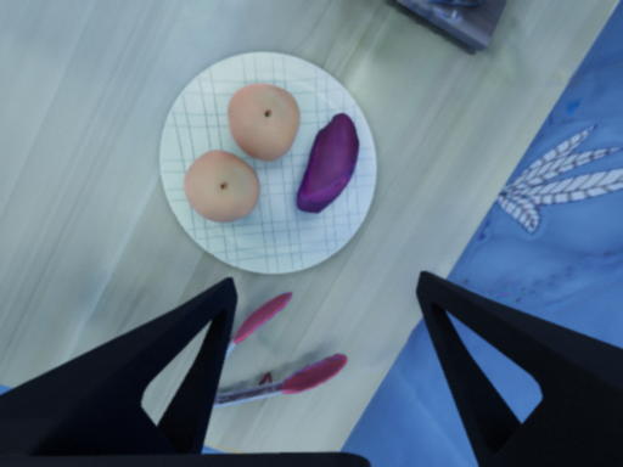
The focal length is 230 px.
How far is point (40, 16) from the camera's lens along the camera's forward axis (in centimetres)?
23.1

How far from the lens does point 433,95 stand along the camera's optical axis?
302mm

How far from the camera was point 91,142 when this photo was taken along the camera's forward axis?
25.5 centimetres

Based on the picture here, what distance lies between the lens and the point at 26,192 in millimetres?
254

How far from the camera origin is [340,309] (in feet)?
1.09

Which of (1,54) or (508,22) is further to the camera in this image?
(508,22)

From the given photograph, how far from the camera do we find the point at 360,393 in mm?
363

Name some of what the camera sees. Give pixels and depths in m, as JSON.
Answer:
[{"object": "purple sweet potato", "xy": [330, 173], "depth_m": 0.248}, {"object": "orange", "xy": [261, 108], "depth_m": 0.217}]

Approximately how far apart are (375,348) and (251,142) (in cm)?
32.9

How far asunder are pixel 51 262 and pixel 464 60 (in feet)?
1.82

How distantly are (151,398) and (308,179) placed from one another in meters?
0.35

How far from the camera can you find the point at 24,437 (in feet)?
0.12

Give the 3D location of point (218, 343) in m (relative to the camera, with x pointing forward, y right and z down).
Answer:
(0.097, -0.038, 0.045)

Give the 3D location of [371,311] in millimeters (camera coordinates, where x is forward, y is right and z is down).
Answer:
(342, 88, 114)

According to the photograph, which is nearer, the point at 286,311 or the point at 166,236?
the point at 166,236

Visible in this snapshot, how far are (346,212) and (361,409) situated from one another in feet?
1.02

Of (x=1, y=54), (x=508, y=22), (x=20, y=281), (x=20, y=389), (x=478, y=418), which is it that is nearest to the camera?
(x=20, y=389)

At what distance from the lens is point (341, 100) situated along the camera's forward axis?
27.8 centimetres
